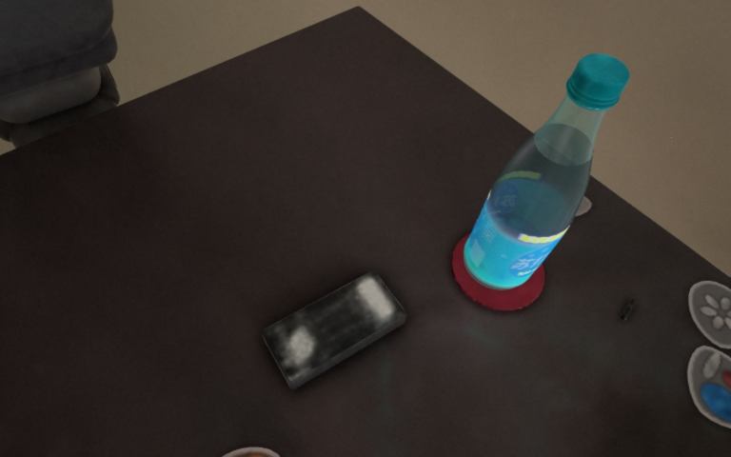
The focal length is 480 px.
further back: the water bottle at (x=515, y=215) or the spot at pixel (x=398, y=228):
the spot at pixel (x=398, y=228)
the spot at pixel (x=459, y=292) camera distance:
454 millimeters
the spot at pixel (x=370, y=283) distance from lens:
435 millimeters
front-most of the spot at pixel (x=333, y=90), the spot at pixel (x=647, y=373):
the spot at pixel (x=647, y=373)
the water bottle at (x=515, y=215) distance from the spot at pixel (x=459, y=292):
120 millimeters
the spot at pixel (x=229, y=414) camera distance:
383 millimeters
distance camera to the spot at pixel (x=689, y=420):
397 millimeters
